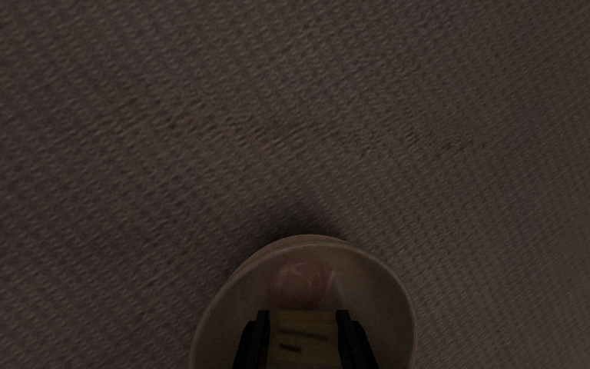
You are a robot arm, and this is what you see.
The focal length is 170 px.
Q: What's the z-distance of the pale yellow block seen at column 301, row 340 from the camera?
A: 10cm
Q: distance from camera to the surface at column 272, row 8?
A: 12cm
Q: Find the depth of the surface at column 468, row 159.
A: 16cm
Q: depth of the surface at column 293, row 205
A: 14cm
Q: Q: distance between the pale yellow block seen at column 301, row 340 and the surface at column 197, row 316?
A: 9cm
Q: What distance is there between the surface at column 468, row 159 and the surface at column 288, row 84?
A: 18cm
